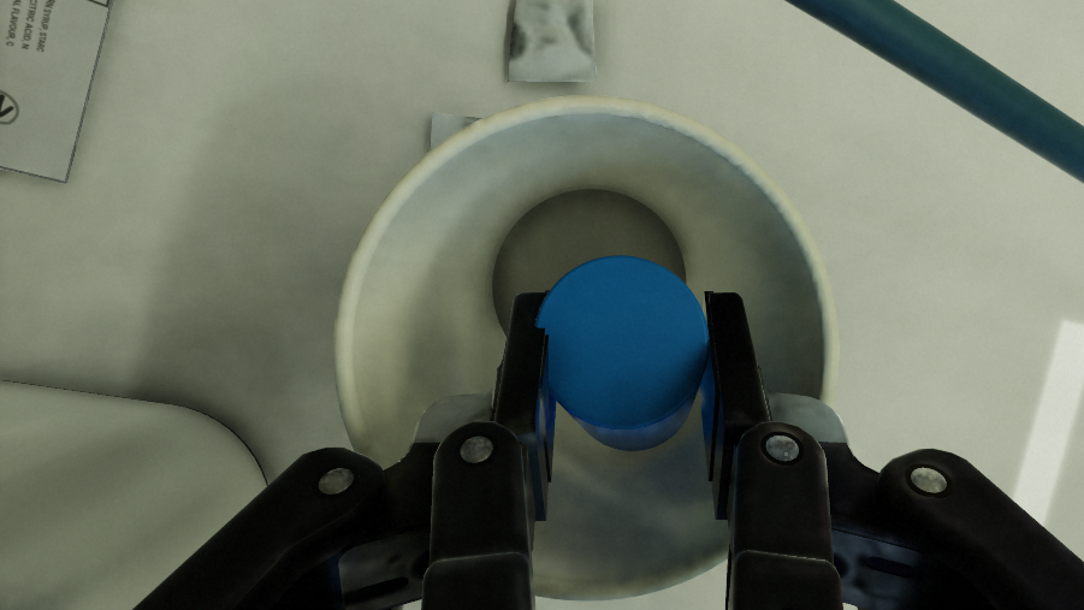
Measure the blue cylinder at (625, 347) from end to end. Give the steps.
Real size ≈ 3.5 cm
Edge pixels: (558, 280), (690, 412)
Size in the image = sqrt((690 - 558)^2 + (412 - 280)^2) = 187 px
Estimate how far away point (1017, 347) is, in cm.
26.1
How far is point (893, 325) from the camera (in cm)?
26.1
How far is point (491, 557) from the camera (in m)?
0.095
